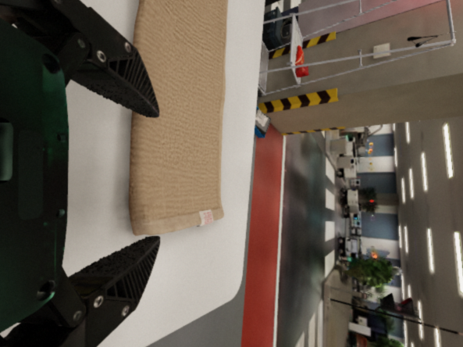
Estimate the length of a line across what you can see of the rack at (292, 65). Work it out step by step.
Actual size ≈ 59.3 cm
Edge pixels: (343, 1), (360, 69)
Size in pixels = √((360 - 343)² + (69 - 1)²) = 70 px
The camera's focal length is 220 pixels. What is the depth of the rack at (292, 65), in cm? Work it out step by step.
Depth = focal length × actual size / size in pixels = 220 × 59.3 / 70 = 186.4 cm
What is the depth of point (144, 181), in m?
0.222
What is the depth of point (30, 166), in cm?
6.1
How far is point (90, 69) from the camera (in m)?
0.107
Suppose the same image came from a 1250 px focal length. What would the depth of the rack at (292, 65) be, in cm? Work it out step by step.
Depth = focal length × actual size / size in pixels = 1250 × 59.3 / 70 = 1058.9 cm
